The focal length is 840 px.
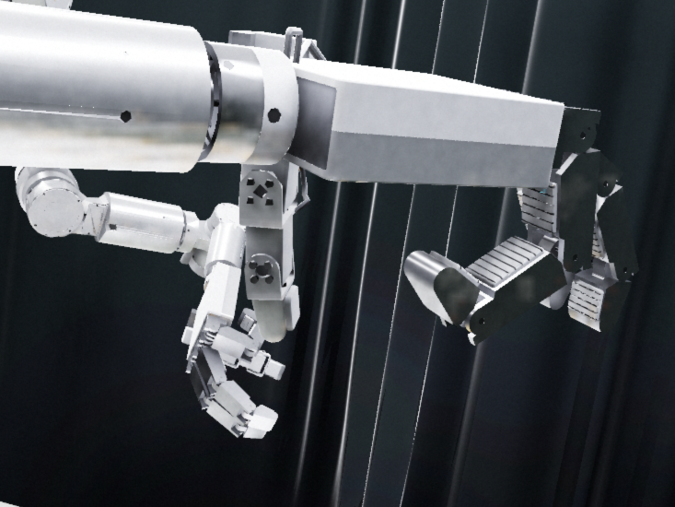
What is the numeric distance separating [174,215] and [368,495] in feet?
4.336

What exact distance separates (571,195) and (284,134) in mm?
126

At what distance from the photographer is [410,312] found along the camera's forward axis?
2.214 meters

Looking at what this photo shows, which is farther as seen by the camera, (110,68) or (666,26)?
(666,26)

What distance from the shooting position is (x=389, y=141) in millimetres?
287

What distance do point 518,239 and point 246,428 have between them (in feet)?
2.423

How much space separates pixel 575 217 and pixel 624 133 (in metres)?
1.491

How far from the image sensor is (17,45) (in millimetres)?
248

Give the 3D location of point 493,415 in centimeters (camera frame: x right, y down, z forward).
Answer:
(34.4, 35.7, 184.5)

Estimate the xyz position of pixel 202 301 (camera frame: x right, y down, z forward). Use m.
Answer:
(-0.184, 0.066, 1.162)

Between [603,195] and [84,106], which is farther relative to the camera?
[603,195]

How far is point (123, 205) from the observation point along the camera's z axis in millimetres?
1206

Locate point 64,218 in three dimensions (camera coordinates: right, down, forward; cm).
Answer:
(-37.4, -4.9, 118.1)

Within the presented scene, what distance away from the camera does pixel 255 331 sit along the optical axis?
1.073 metres

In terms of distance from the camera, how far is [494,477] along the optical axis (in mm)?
1852

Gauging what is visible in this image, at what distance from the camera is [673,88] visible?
1662 millimetres

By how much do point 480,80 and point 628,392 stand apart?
0.752 meters

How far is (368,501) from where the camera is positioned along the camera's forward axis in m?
2.305

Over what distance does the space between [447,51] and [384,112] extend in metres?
1.933

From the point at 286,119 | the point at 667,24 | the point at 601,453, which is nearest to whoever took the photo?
the point at 286,119

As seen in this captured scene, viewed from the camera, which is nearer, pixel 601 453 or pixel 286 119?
pixel 286 119

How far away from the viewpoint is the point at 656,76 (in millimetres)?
1667

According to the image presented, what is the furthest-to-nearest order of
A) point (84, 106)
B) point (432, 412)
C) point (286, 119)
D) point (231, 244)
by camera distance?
point (432, 412) > point (231, 244) > point (286, 119) > point (84, 106)
